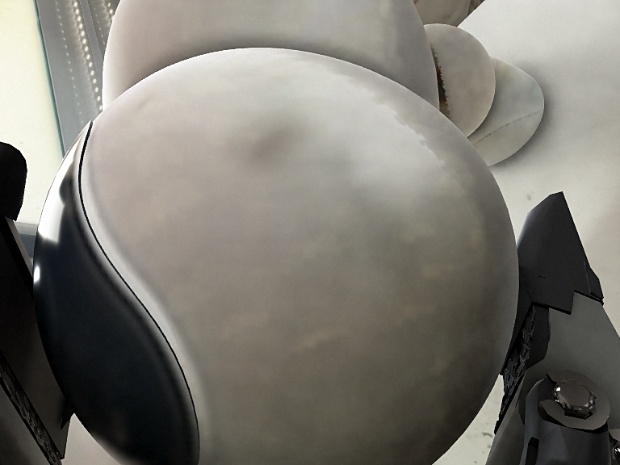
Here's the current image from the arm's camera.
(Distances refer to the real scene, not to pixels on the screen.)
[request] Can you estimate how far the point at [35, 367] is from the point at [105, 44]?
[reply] 1094 mm.
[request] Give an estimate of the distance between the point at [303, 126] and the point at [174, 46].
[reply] 43 mm.
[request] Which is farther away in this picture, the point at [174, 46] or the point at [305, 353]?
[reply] The point at [174, 46].
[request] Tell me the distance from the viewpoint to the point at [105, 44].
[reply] 1093 mm.
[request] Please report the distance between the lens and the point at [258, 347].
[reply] 74 mm.
